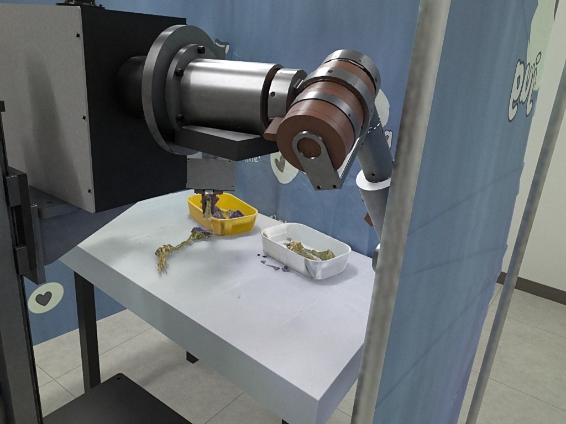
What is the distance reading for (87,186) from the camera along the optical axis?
0.660 meters

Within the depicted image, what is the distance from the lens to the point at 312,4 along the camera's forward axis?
1300mm

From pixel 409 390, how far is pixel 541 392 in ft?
5.314

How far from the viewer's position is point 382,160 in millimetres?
658

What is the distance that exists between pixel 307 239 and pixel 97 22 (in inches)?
34.99

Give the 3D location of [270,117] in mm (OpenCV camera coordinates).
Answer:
(-15, -116, 568)

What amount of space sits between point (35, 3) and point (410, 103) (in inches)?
47.13

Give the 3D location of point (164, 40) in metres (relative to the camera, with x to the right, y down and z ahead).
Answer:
(-0.147, -0.214, 0.575)

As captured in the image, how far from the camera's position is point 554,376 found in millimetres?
2058

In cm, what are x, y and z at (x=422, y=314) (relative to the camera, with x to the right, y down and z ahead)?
(19.6, 14.5, 65.0)

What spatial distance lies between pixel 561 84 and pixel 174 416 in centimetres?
118.0

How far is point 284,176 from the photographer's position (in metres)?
1.510

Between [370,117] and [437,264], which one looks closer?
[370,117]

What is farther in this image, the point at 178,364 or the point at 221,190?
the point at 178,364

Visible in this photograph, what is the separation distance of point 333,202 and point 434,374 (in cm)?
68.6

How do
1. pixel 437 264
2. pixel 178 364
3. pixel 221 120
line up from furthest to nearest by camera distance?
pixel 178 364 > pixel 437 264 > pixel 221 120

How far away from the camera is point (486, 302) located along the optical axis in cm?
97.9

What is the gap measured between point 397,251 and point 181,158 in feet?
1.456

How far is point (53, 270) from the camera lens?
4.848 feet

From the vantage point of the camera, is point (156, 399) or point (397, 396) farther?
point (156, 399)

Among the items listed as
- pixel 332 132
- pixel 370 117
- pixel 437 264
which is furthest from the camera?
pixel 437 264

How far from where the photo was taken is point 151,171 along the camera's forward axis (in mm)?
733

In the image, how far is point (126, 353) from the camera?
78.08 inches
